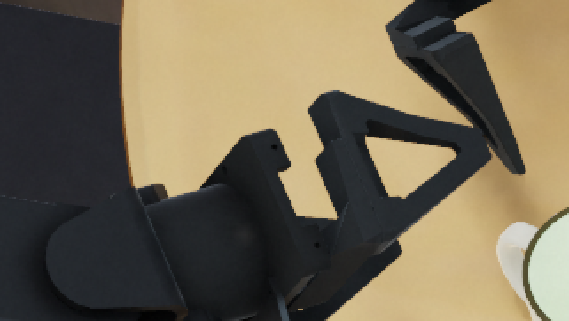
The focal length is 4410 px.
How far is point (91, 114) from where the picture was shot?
2768mm

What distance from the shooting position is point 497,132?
197.8cm

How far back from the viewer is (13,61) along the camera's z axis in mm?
2795

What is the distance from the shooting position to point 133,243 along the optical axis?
177.5 centimetres

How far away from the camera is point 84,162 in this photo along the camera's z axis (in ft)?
9.018

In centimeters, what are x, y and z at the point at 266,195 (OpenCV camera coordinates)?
(-0.7, 1.4, 179.6)

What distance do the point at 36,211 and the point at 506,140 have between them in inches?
11.36

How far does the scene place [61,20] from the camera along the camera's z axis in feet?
9.215

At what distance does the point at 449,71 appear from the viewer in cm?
195.6

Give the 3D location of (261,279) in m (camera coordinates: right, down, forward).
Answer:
(-0.009, 0.049, 1.809)

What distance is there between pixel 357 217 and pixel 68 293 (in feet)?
0.397

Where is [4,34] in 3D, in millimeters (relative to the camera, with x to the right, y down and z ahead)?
(-178, -80, 2806)

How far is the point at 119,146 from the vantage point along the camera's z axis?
275.3 cm

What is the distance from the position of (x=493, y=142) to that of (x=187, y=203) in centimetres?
23.3

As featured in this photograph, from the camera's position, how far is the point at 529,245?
6.562 ft

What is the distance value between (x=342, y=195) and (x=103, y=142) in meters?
0.978
